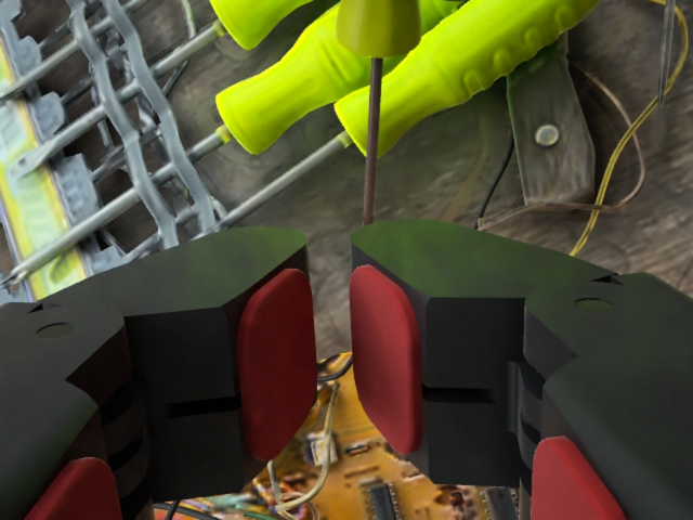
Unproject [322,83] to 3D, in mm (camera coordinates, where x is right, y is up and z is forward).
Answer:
(-8, 57, 252)

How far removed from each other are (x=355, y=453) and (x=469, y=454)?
10.9 centimetres

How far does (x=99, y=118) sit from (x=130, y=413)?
0.191m

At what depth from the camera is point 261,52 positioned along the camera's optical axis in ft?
0.966

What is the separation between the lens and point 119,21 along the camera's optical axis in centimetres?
29.9

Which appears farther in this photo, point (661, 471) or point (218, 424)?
point (218, 424)

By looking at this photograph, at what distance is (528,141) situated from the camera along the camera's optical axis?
0.799ft

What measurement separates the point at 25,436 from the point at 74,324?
0.111 ft

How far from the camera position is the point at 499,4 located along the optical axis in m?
0.227

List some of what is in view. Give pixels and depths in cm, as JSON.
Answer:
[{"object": "green screwdriver", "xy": [401, 30], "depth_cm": 17.7}]

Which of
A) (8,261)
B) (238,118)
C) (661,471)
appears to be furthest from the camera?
(8,261)

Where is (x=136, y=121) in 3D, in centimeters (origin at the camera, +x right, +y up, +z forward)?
(-8.3, 5.5, 31.0)

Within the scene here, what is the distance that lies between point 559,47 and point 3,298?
0.739 ft

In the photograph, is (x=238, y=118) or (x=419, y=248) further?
(x=238, y=118)

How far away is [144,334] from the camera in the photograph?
0.134 meters

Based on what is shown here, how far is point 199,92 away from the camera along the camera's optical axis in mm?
302

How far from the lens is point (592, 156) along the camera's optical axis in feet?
0.785

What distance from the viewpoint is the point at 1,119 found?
0.313m
